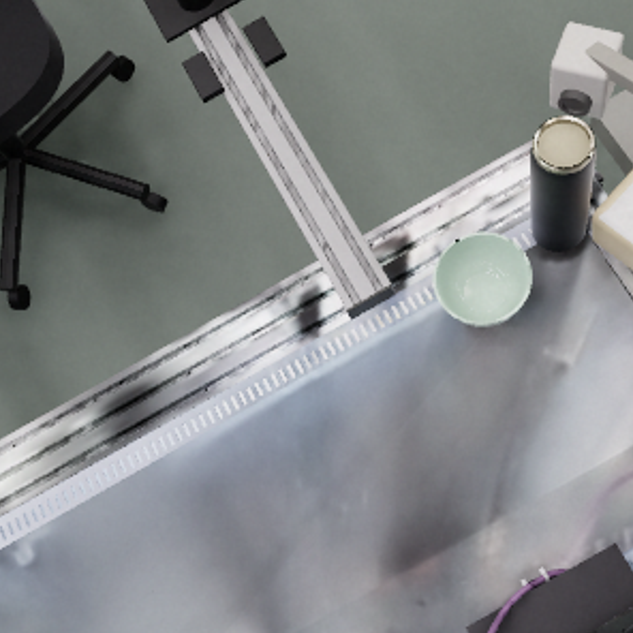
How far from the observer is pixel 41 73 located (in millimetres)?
1670

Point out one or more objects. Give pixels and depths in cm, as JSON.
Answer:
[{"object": "dark flask", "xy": [565, 191], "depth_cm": 91.9}, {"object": "green bowl", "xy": [482, 276], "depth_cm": 107.4}]

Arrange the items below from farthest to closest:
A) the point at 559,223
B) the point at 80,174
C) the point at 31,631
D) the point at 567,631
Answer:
the point at 80,174 → the point at 31,631 → the point at 559,223 → the point at 567,631

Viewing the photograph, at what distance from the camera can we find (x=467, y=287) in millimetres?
1073

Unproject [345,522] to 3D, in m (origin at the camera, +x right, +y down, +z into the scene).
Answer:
(0.033, 0.231, 1.023)

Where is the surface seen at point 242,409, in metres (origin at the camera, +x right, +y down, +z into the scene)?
(-0.086, 0.110, 1.094)

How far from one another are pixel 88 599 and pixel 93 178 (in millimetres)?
1174

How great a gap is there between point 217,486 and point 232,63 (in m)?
0.541

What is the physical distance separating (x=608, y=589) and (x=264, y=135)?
0.671m

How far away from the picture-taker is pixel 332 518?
102.8 centimetres

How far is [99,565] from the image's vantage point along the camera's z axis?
107.1 centimetres

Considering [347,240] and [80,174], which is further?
[80,174]

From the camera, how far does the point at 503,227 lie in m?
1.095

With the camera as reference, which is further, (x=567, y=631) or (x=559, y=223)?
(x=559, y=223)

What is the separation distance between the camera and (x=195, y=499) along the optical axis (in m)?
1.071

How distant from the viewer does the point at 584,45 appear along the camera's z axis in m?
0.747

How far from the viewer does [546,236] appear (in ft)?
3.390

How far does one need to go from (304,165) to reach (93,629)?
1.971ft
